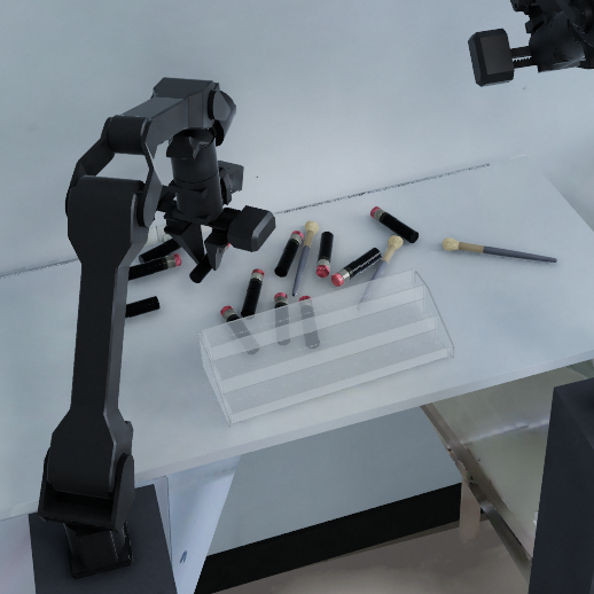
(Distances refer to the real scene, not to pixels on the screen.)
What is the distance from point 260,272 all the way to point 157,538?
1.377 ft

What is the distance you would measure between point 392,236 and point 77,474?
61.0cm

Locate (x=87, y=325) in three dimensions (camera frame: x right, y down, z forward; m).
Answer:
(-0.208, 0.028, 1.107)

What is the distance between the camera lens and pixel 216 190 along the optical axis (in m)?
1.380

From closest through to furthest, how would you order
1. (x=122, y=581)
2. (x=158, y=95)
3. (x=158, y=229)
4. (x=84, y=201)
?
(x=84, y=201)
(x=122, y=581)
(x=158, y=95)
(x=158, y=229)

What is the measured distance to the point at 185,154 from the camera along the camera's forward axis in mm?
1307

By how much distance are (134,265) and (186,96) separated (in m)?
0.336

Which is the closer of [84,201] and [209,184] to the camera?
[84,201]

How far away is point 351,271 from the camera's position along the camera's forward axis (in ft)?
4.869

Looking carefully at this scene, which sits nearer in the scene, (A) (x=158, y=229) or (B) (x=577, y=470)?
(B) (x=577, y=470)

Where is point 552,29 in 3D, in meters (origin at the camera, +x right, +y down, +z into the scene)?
(0.282, -0.296, 1.226)

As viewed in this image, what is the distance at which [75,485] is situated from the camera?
3.662ft

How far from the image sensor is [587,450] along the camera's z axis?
128.0cm

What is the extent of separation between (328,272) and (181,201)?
232 mm

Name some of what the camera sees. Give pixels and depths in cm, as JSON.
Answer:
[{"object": "clear organizer", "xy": [374, 330], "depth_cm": 139.4}]

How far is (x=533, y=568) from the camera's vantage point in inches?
61.45

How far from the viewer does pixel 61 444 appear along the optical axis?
1116 mm

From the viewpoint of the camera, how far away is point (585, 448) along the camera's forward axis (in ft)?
4.218
